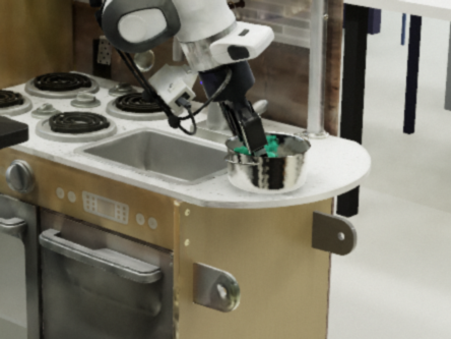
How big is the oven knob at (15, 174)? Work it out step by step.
Real span ≈ 4.7 cm
Endpoints: (13, 163), (20, 191)
Span in pixels = √((20 - 13)² + (191 - 163)²) = 29 px
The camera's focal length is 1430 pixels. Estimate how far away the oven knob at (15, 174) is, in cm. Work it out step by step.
Depth = focal length × real span / span in pixels = 1430 × 4.7 / 29 = 231.8 cm
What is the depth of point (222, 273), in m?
2.13
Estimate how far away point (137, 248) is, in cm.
220.4
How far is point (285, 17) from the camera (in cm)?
236.5
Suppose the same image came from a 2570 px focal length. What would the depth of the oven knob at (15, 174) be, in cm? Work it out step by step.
Depth = focal length × real span / span in pixels = 2570 × 4.7 / 29 = 416.5 cm
